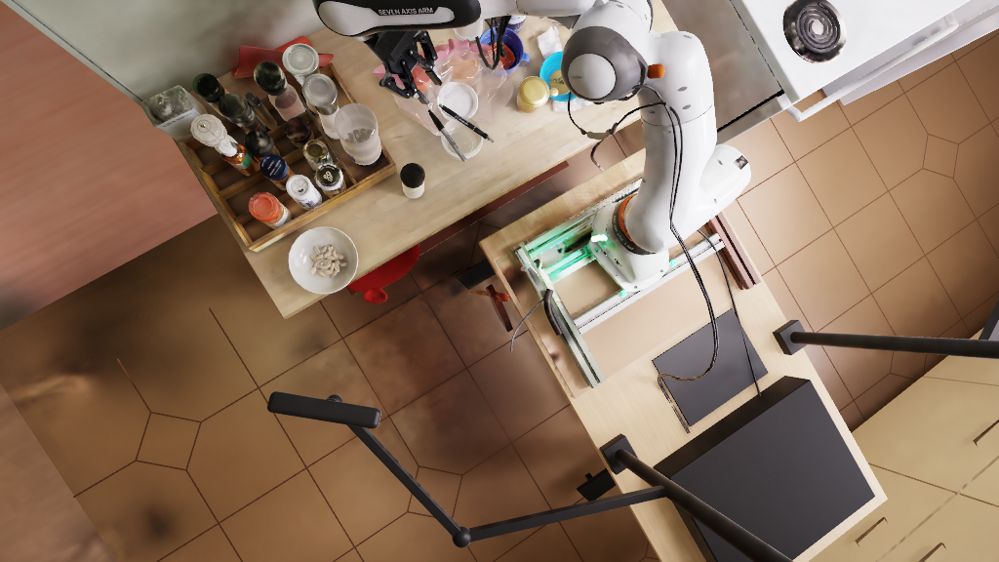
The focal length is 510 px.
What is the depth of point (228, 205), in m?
1.10
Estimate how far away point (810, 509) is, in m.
1.24
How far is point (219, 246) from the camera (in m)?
1.95
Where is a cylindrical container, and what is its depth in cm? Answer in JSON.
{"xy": [320, 90], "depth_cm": 96.4}
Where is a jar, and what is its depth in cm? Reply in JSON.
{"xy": [271, 166], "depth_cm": 102.3}
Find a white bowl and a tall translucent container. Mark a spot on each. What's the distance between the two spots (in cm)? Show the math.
White bowl: at (299, 253), depth ≈ 110.4 cm
Tall translucent container: at (359, 150), depth ≈ 101.9 cm
Difference across the image ≈ 25.4 cm
Depth difference = 110.4 - 101.9 = 8.5 cm
Distance = sqrt(difference across the image^2 + depth difference^2) = sqrt(25.4^2 + 8.5^2) = 26.8 cm
